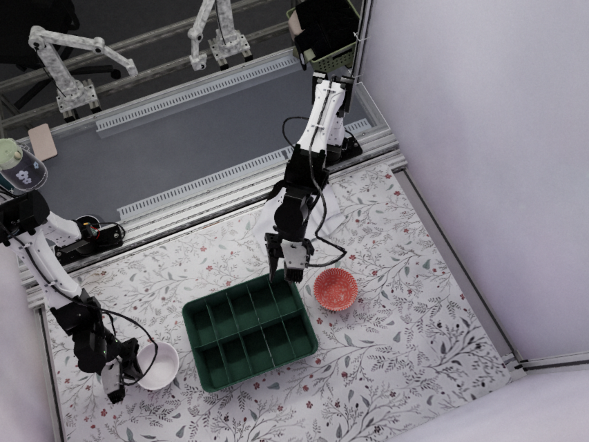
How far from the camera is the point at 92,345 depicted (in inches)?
35.93

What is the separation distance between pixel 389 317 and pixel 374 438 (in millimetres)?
304

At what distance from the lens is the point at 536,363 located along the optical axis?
108.9 cm

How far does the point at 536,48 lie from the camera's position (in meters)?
0.776

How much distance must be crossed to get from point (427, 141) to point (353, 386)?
2.299 feet

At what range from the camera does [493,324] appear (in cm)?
122.8

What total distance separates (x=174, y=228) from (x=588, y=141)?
1.041m

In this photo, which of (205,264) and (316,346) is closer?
(316,346)

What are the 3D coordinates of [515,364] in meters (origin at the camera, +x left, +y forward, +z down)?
(-0.580, 1.166, 0.379)

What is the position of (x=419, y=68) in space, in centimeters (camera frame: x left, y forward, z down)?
(-32.6, 114.8, -39.8)

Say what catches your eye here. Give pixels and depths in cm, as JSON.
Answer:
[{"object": "olive green basket", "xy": [315, 66], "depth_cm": 146.5}, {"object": "pale phone", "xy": [36, 139], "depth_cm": 143.1}, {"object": "plastic drinking bottle", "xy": [34, 169], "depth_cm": 130.7}, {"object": "dark green box", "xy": [221, 330], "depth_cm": 118.4}, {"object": "black cloth", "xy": [341, 22], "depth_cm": 141.5}]

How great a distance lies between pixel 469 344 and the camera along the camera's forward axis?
1.169 metres

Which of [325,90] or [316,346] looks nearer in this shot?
[325,90]

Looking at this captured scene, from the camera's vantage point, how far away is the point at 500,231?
1078 millimetres

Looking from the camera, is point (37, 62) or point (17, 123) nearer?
point (17, 123)

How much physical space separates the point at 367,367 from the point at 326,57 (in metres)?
0.973

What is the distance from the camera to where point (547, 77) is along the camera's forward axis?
0.777 meters

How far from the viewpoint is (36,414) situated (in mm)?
1085
